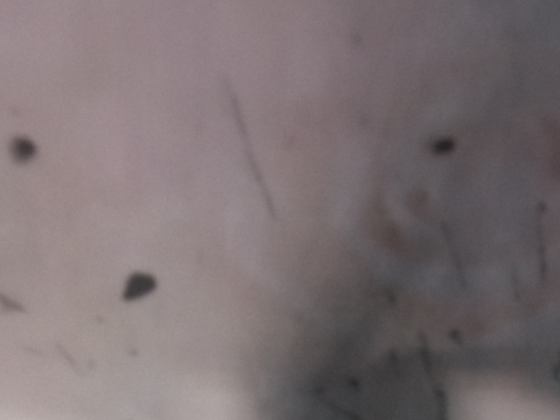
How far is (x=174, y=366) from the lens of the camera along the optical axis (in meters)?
0.115

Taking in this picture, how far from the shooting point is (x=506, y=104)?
103 millimetres

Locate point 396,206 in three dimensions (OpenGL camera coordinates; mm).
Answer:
(15, 0, -107)

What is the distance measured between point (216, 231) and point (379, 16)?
33 mm

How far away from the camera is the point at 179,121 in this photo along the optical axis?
0.107m

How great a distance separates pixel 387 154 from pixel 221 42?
2.4 cm

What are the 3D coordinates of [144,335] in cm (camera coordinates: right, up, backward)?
(-1.7, -1.6, -11.4)

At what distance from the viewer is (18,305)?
0.114 metres

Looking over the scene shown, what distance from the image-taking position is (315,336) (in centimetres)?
11.2

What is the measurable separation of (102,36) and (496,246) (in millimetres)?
54

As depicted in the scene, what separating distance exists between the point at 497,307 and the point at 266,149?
0.036 m

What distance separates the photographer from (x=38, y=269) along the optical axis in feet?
0.370

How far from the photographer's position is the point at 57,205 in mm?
111

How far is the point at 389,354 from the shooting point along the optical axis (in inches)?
4.41

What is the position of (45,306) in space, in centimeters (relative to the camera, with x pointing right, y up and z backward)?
(-3.0, -1.2, -11.4)

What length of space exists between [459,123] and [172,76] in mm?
35

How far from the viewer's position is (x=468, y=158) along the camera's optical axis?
10.5cm
